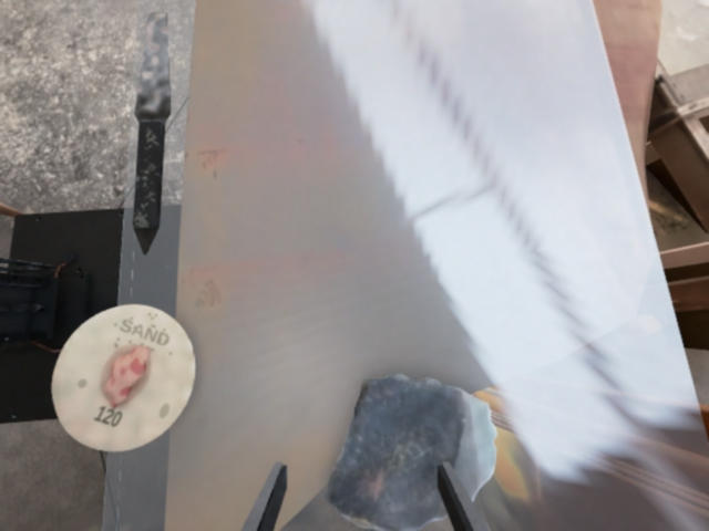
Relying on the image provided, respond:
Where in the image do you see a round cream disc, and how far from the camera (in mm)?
(111,427), 174 mm

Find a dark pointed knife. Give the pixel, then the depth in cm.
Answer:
(147,110), 21.1 cm

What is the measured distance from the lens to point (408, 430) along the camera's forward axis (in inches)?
6.70

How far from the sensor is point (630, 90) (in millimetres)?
233

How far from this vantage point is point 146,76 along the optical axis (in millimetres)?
215

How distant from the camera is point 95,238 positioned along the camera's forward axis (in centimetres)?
68.2

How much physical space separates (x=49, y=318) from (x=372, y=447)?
2.666 ft

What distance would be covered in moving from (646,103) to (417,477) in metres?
0.35

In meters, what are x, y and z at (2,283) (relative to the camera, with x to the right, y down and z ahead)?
(-0.713, 0.037, 0.542)

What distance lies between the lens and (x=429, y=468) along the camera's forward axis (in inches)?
6.54

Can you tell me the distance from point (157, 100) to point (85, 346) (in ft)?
0.63

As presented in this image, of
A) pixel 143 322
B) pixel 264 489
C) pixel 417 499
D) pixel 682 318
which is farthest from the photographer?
pixel 682 318

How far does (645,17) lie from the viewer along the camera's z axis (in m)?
0.25

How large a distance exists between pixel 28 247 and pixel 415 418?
3.314ft

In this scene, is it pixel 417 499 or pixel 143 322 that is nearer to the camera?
pixel 417 499

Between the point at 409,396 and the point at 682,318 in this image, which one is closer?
the point at 409,396

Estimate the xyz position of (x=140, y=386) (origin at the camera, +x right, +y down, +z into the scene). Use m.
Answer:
(-0.144, 0.081, 0.179)

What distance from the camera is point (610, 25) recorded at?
0.24 m

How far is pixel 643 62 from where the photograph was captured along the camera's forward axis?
0.24 m
